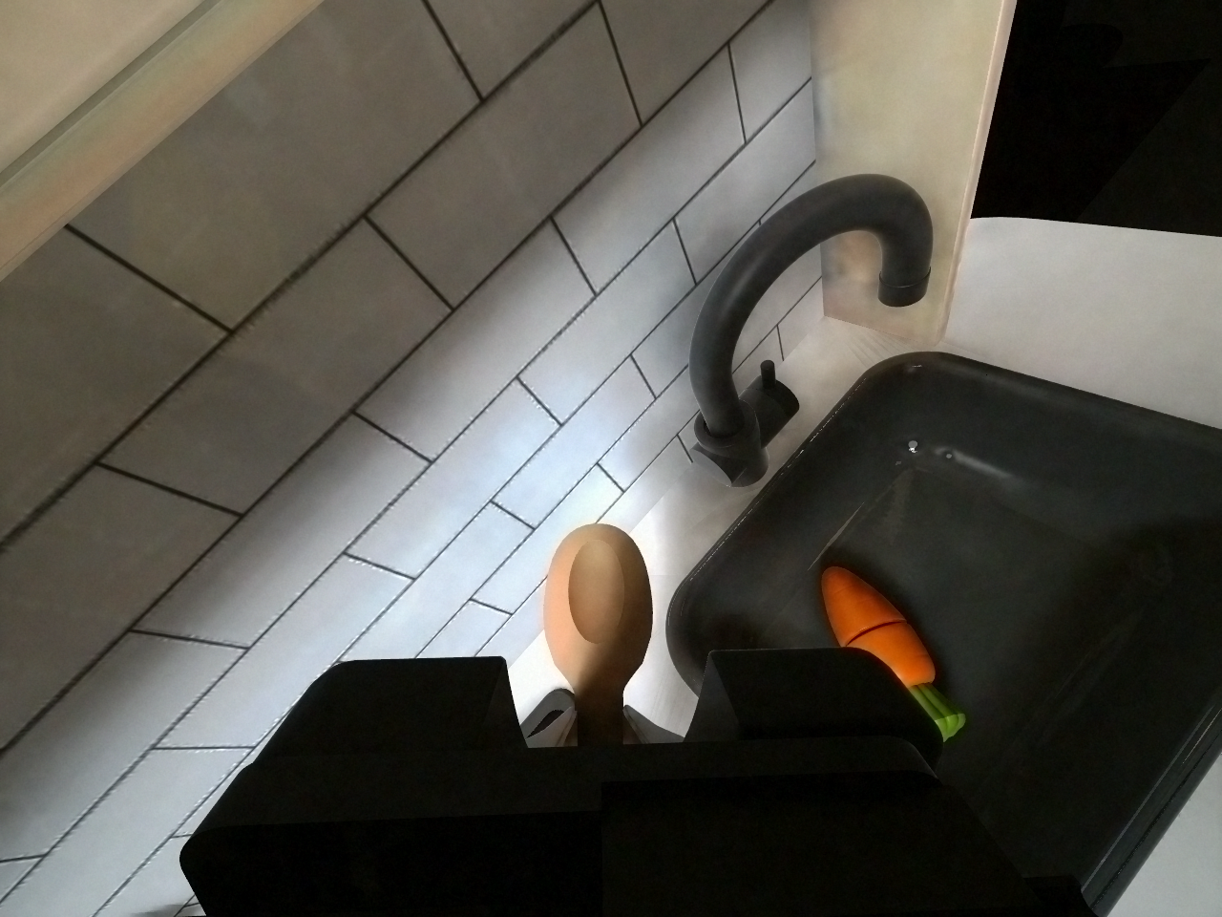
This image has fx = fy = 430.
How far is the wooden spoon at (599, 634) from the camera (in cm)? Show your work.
True size ≈ 3.4 cm
Endpoints: (545, 634), (650, 634)
Size in the image = 650 − 545 = 105 px
Distance = focal length × true size / size in the image = 430 × 3.4 / 105 = 13.9 cm
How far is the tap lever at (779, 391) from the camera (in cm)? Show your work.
True size ≈ 2.9 cm
Endpoints: (759, 375), (798, 405)
Size in the image = √((798 − 759)² + (405 − 375)²) = 49 px
Distance = focal length × true size / size in the image = 430 × 2.9 / 49 = 25.4 cm
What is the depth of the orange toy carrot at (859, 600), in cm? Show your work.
True size ≈ 3.8 cm
Endpoints: (847, 570), (871, 630)
Size in the image = √((871 − 847)² + (630 − 570)²) = 65 px
Distance = focal length × true size / size in the image = 430 × 3.8 / 65 = 25.1 cm
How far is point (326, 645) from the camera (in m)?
0.186
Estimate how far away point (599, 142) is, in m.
0.153
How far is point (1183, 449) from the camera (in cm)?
18.7
